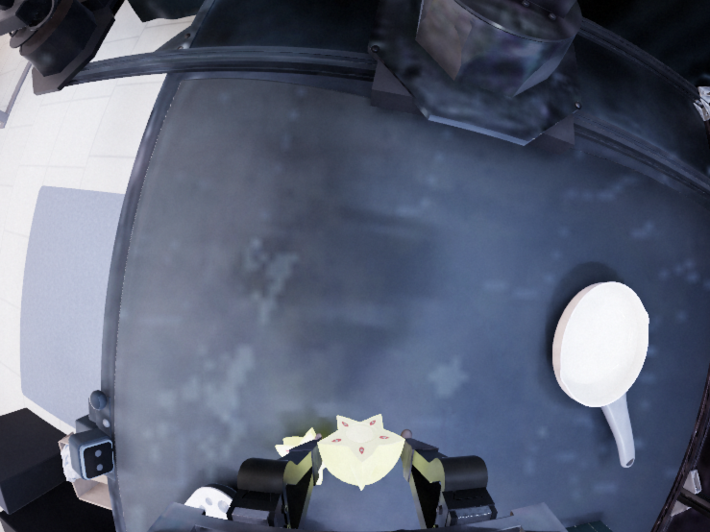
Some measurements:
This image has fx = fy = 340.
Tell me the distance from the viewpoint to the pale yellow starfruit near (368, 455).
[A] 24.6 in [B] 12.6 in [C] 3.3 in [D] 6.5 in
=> [D]
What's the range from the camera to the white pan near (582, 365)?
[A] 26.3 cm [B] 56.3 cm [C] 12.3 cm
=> [A]
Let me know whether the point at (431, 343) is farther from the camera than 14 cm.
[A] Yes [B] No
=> [A]
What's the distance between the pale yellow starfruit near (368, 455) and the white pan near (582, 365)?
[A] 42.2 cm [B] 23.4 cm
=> [B]
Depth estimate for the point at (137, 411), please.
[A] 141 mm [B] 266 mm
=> [B]
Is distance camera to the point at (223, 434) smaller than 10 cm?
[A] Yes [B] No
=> [B]
